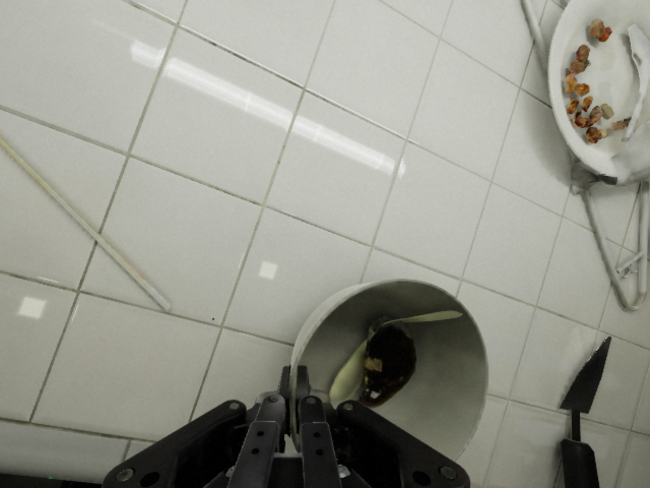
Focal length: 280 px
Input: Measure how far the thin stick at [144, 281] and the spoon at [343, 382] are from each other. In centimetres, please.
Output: It's about 18.3 centimeters.
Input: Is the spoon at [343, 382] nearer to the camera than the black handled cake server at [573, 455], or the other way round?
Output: Pretty sure it's the spoon.
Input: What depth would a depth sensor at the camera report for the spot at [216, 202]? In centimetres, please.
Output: Looks like 22.9 centimeters.
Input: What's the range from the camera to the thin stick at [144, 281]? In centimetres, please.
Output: Maybe 20.9 centimeters.
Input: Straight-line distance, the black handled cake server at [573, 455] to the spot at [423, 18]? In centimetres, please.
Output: Estimated: 50.3 centimeters.
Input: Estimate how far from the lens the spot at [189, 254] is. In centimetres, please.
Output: I'd say 22.3 centimeters.
